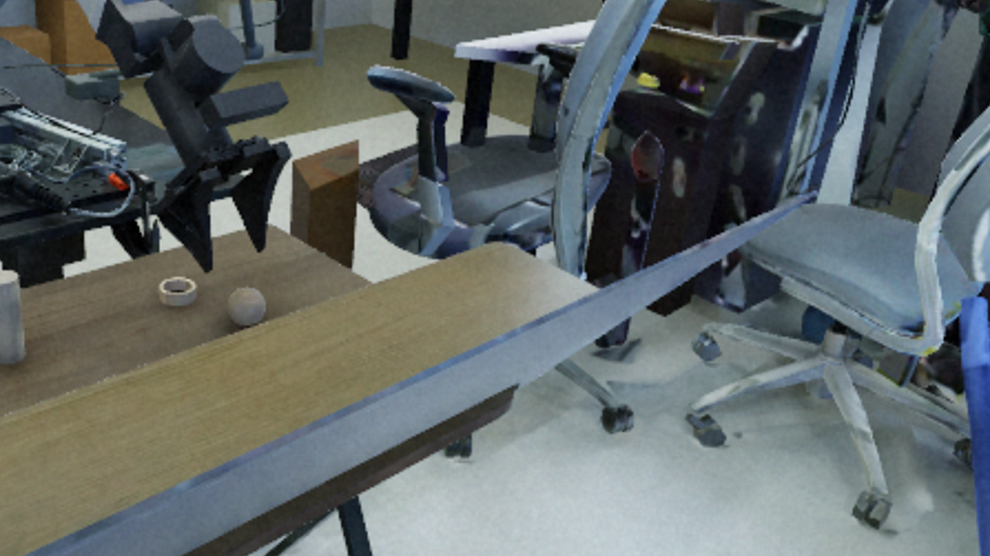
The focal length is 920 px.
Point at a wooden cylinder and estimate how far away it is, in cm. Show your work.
Position in the image: (5, 353)
Endpoints: (0, 270), (10, 362)
Size in pixels = sqrt((10 - 0)^2 + (362 - 270)^2) = 93 px
Actual size: about 9.4 cm
Distance = focal length * actual size / size in pixels = 920 * 9.4 / 93 = 93.0 cm
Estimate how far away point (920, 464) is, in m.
2.035
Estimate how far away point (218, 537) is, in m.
0.718
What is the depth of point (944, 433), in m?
2.151
